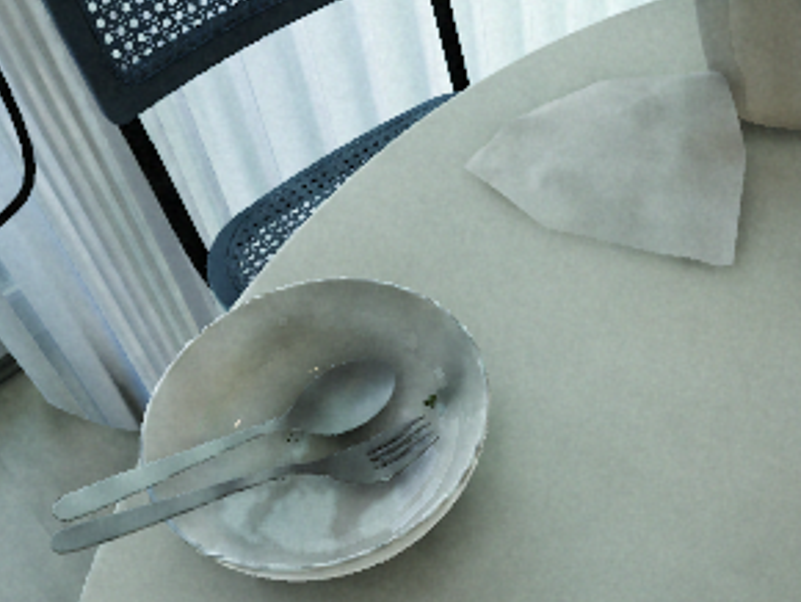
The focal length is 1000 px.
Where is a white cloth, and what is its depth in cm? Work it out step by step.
Location: (658, 164)
Opposite edges: (492, 140), (742, 171)
Apparent size = sqrt((742 - 492)^2 + (171 - 140)^2) = 252 px
Physical size ≈ 17.2 cm
Depth = focal length * physical size / apparent size = 1000 * 17.2 / 252 = 68.3 cm
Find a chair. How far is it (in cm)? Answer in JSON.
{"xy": [109, 78], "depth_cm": 97.7}
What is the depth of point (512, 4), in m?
1.693
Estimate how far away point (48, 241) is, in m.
1.239
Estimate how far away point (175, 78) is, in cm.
102.8
